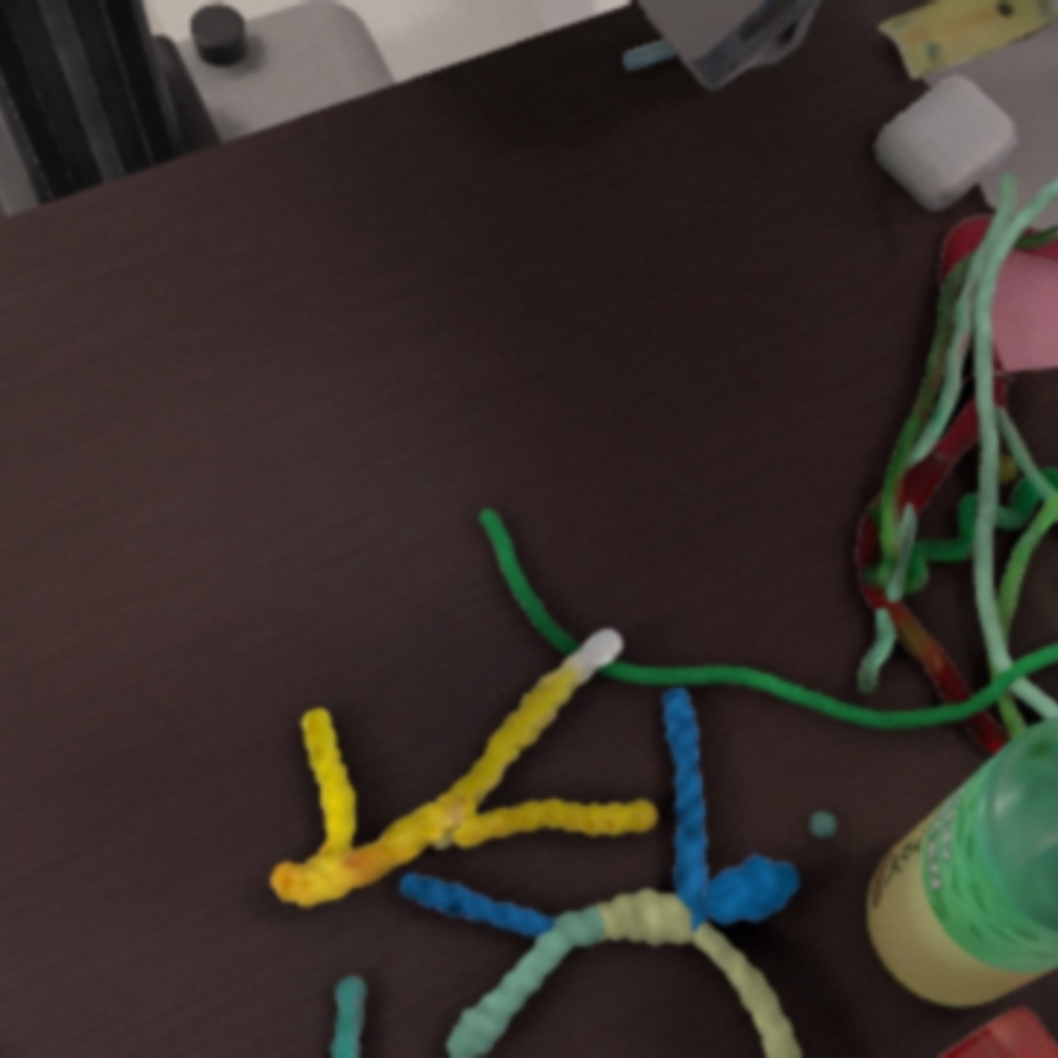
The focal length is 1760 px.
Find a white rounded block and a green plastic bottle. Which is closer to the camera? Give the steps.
White rounded block: at (983, 136), depth ≈ 73.8 cm
Green plastic bottle: at (930, 909), depth ≈ 54.3 cm
Depths: 54.3 < 73.8
Closer: green plastic bottle
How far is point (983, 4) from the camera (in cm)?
78.3
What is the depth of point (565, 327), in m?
0.692
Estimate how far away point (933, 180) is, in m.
0.724
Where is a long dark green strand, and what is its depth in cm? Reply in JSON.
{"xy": [889, 492], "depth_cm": 66.3}
